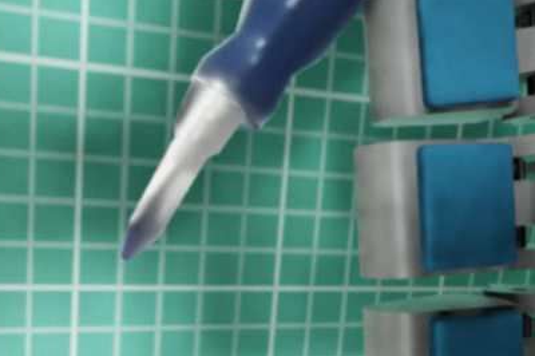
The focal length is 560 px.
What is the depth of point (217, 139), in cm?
10.8
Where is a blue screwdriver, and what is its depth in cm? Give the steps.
Position in the image: (317, 6)
Edges: (202, 57), (274, 114)
Span in the image = √((274 - 202)² + (114 - 57)²) = 92 px
Actual span ≈ 1.8 cm
Depth = focal length · actual span / span in the image = 560 · 1.8 / 92 = 11.0 cm
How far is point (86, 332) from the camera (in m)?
0.132
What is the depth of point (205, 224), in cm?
13.7
